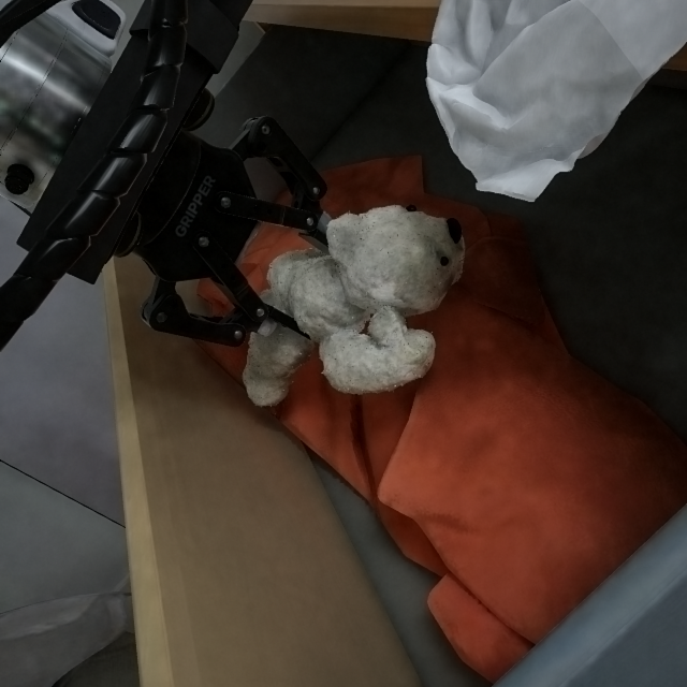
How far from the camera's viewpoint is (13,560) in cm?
114.9

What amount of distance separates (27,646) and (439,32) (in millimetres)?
810

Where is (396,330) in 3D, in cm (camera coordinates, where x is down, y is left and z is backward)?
(-0.7, -3.0, -34.2)

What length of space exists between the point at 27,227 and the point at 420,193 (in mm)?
423

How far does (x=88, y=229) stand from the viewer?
16.5 centimetres

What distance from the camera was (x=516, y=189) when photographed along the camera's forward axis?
0.20 metres

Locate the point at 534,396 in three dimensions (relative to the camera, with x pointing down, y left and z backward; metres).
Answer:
(0.028, -0.101, -0.327)

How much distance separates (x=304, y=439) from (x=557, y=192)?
279 millimetres

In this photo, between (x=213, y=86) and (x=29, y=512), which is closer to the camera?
(x=213, y=86)

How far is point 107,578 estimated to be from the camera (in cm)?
125.0

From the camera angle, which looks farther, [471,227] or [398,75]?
[398,75]

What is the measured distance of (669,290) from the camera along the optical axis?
371 mm

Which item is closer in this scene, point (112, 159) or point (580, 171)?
point (112, 159)

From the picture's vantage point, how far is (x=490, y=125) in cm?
20.9

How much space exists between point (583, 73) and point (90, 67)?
0.719 feet

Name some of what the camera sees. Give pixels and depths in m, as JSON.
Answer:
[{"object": "white plush dog", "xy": [407, 256], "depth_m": 0.338}]

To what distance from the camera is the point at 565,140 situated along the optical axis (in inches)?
7.62

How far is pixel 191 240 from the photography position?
1.129 feet
